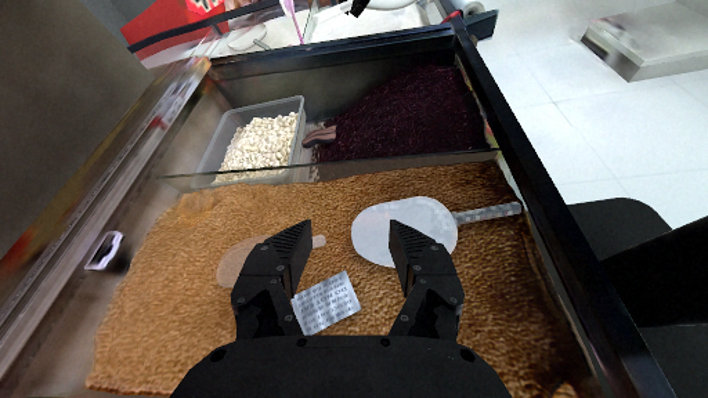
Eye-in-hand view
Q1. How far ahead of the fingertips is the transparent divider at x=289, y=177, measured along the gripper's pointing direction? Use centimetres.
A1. 31.0 centimetres

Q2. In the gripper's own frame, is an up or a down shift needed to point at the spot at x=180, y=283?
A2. down

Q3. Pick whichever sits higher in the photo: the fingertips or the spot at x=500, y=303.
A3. the fingertips

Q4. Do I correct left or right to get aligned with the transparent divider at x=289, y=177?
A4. left

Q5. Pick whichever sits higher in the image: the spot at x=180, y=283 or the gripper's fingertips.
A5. the gripper's fingertips

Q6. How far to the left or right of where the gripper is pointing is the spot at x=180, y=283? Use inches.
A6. 12.5 inches to the left

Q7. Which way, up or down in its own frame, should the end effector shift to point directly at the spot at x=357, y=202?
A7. down

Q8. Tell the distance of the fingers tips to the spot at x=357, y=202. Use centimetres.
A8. 27.2 centimetres

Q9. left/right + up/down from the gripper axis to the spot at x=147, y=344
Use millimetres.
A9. 325 millimetres to the left, 238 millimetres down

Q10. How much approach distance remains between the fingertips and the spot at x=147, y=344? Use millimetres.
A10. 85 millimetres

